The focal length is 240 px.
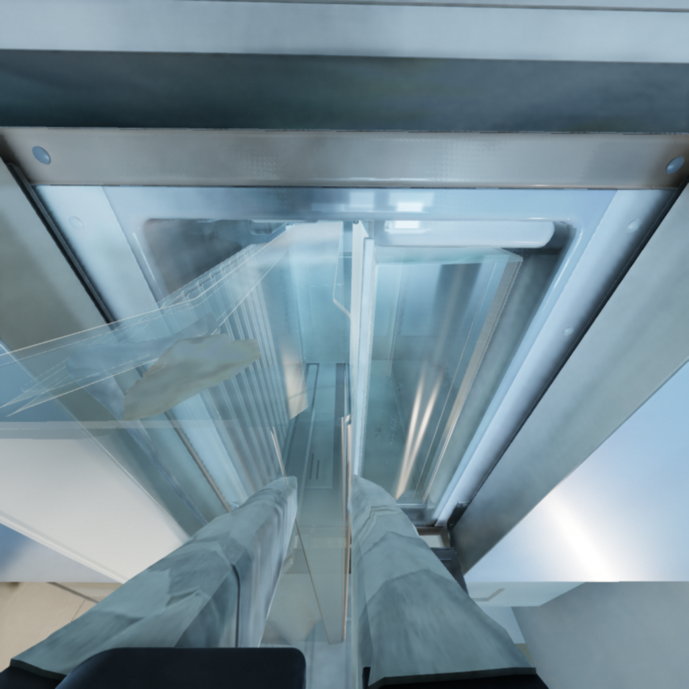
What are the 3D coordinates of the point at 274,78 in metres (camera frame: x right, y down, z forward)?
(-0.047, -0.181, 0.161)

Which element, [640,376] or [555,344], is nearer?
[640,376]

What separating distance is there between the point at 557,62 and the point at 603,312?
164 millimetres

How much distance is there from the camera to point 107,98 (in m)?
0.200

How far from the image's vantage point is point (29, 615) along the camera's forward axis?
0.739 metres

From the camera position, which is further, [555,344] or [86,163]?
[555,344]

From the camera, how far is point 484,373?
267 mm

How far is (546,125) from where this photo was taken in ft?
0.863

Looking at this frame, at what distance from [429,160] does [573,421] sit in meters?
0.238

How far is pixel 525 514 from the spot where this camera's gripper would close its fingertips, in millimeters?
297

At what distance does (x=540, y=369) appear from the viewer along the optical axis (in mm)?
230

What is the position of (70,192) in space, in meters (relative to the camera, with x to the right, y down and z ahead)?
(-0.171, -0.095, 0.148)

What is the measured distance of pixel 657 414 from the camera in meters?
0.164

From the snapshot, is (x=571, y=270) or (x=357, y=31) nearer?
(x=357, y=31)

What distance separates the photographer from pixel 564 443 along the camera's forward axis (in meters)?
0.213

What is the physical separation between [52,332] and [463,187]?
0.912ft

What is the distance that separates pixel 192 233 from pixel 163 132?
0.312 ft

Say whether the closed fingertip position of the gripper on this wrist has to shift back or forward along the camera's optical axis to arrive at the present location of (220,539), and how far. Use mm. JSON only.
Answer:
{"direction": "back", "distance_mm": 40}

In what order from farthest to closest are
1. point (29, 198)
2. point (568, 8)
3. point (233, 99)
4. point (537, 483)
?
point (537, 483), point (233, 99), point (29, 198), point (568, 8)

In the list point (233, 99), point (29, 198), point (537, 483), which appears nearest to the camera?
point (29, 198)

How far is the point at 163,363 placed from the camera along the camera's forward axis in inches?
2.98

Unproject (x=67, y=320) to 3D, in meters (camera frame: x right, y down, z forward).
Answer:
(-0.188, -0.016, 0.160)

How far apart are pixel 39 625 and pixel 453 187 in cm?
157.9

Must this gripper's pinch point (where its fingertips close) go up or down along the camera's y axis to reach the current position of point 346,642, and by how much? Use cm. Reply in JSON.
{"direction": "down", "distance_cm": 33.5}

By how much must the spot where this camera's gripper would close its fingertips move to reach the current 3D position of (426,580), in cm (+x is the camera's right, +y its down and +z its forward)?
(1.9, -2.0, -5.0)

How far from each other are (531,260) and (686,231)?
0.075 meters

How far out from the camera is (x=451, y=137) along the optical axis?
0.133 meters
